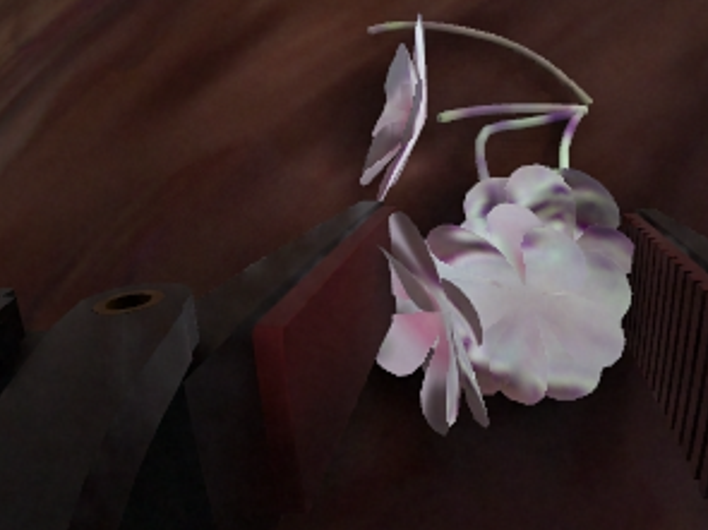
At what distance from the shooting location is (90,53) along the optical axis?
7.53 inches

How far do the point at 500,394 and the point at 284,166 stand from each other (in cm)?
7.6

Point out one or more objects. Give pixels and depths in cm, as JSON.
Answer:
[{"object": "loose pink blossom sprig", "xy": [486, 284], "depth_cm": 11.7}]

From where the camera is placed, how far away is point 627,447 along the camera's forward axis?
0.112 metres

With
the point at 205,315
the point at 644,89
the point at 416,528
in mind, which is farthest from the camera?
the point at 644,89

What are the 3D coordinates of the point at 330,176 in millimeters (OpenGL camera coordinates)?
(-6, 21, -150)

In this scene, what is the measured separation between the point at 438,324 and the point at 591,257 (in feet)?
0.102

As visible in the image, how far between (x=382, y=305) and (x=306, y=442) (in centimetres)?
4.8

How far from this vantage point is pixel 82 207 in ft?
0.540

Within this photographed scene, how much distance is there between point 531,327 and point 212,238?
7.9cm

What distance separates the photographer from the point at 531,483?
0.371ft

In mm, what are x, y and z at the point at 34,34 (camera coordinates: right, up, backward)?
(-121, 87, -205)

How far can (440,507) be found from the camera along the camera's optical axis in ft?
0.378

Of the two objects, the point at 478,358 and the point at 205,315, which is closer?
the point at 205,315

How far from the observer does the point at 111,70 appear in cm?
18.5

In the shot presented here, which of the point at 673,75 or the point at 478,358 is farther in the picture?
the point at 673,75

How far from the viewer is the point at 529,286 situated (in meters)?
0.112

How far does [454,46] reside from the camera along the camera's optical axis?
160mm
